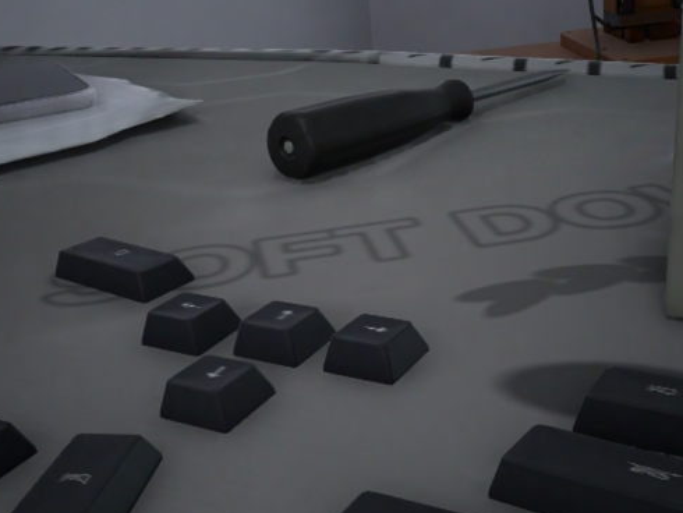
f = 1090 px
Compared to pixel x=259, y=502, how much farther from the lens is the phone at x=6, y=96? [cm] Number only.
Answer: 28.1
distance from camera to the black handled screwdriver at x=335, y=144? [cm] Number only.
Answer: 34.8
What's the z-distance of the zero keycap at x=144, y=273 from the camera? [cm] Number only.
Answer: 27.1
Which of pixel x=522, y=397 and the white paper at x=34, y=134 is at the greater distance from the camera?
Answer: white paper at x=34, y=134
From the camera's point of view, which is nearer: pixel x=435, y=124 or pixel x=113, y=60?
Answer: pixel x=435, y=124
